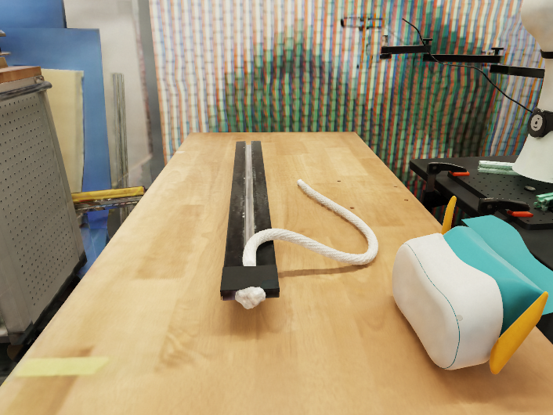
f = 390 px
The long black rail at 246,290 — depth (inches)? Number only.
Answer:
17.4
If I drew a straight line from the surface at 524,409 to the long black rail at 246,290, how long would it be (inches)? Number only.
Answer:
11.7
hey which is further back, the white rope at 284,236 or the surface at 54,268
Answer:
surface at 54,268
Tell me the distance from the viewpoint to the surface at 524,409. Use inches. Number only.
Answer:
14.4
